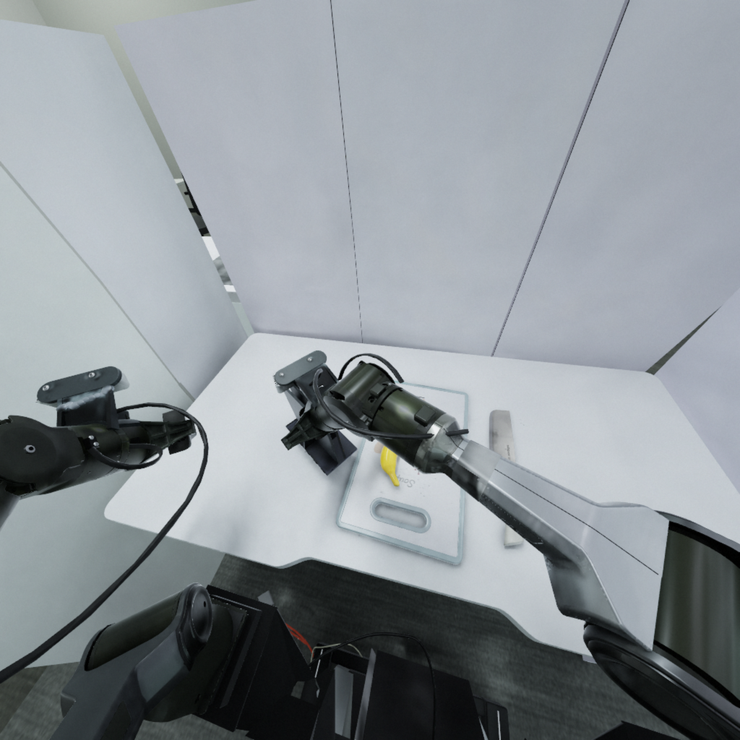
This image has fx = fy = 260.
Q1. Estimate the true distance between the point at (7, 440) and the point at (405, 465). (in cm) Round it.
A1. About 51 cm.

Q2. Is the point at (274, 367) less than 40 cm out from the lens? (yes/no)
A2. No

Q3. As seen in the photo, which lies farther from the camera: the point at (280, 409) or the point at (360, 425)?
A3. Probably the point at (280, 409).

